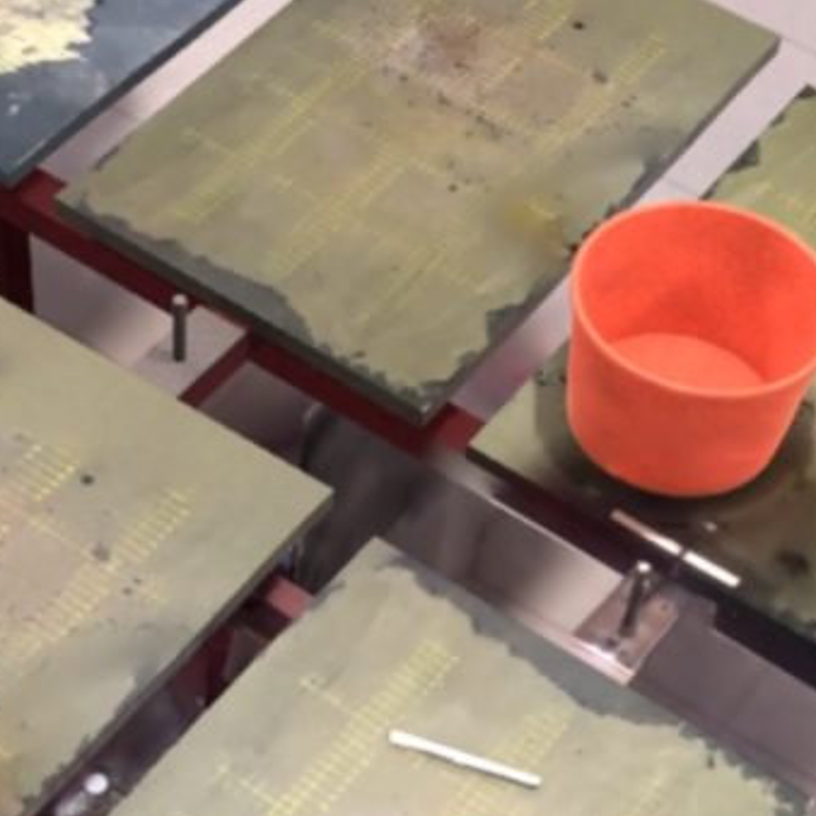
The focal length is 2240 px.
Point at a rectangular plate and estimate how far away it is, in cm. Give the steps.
Location: (643, 602)
Opposite edges: (605, 598), (660, 644)
Apparent span = sqrt((660 - 605)^2 + (644 - 598)^2) = 72 px
True span: about 6.1 cm
Distance = focal length * true span / apparent span = 2240 * 6.1 / 72 = 189.8 cm
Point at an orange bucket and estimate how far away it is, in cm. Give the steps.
Location: (657, 392)
Opposite edges: (701, 496), (708, 203)
Apparent span = sqrt((708 - 701)^2 + (496 - 203)^2) = 293 px
True span: about 24.9 cm
Distance = focal length * true span / apparent span = 2240 * 24.9 / 293 = 190.4 cm
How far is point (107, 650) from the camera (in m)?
1.776
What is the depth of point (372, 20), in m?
2.238
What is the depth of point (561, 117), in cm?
217.2
